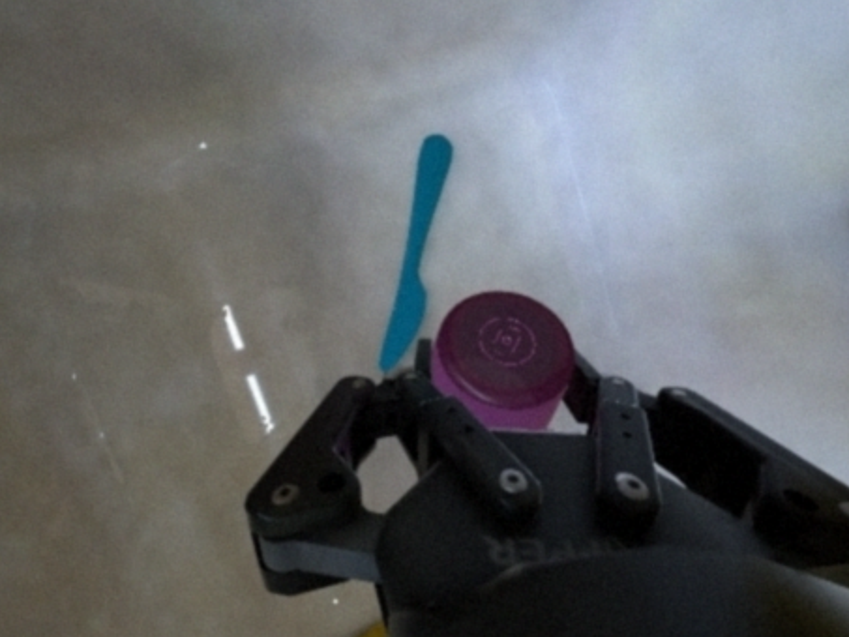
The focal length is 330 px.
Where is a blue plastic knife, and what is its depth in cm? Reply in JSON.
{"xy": [409, 302], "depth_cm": 23.7}
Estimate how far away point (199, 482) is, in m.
0.223
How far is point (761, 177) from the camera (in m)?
0.161
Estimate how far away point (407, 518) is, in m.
0.069
